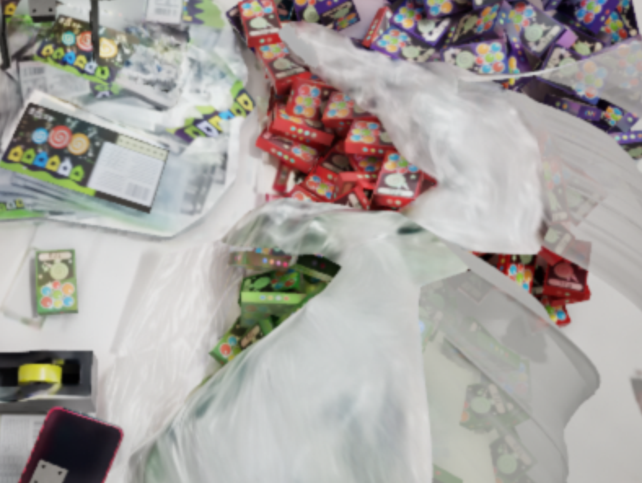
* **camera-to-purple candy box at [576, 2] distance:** 4 feet.
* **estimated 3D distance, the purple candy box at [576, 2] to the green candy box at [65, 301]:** 2 feet.
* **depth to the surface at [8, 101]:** 4 feet.
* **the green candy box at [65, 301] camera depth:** 4 feet.
